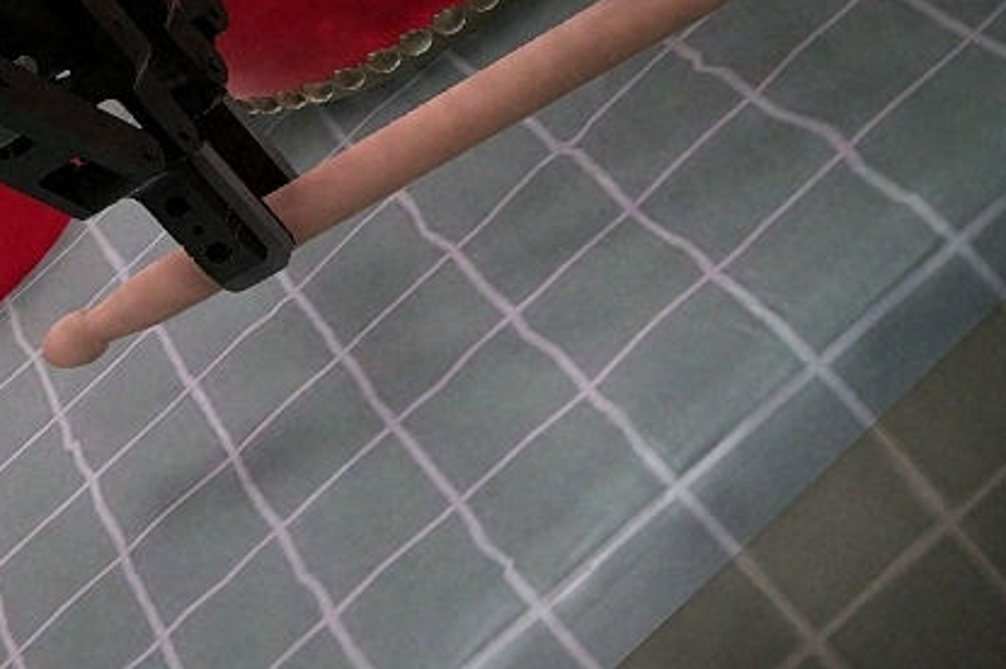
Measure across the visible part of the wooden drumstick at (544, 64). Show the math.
Real size ≈ 1.5 cm
Endpoints: (531, 41), (563, 96)
Apparent size = √((563 − 531)² + (96 − 41)²) = 64 px
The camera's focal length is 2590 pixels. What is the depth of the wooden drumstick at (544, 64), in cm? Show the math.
Depth = focal length × real size ÷ apparent size = 2590 × 1.5 ÷ 64 = 60.7 cm
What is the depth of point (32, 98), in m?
0.57
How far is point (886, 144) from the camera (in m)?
0.57
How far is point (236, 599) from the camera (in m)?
0.63
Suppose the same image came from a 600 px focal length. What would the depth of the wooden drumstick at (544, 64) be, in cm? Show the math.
Depth = focal length × real size ÷ apparent size = 600 × 1.5 ÷ 64 = 14.1 cm
